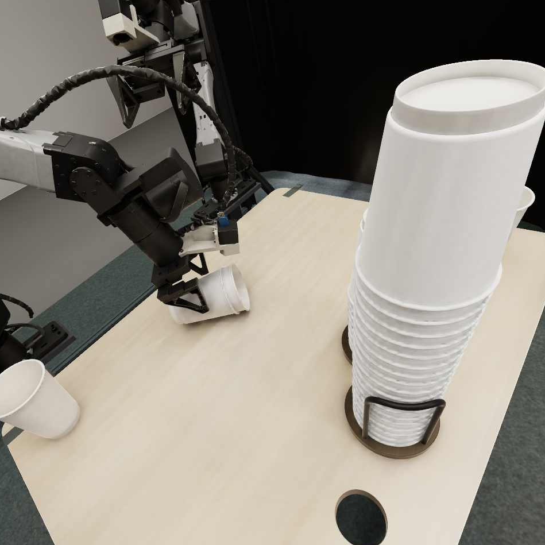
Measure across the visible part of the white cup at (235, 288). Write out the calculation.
Real size ≈ 8.1 cm
Edges: (228, 265), (243, 310)
Size in the image = √((243 - 228)² + (310 - 265)²) = 47 px
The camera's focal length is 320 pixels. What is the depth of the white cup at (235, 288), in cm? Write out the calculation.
Distance = focal length × real size / size in the image = 320 × 8.1 / 47 = 55.1 cm
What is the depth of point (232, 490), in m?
0.386
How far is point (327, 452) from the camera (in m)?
0.389
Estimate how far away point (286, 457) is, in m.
0.396
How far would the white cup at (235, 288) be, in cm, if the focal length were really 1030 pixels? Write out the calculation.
Distance = focal length × real size / size in the image = 1030 × 8.1 / 47 = 177.5 cm
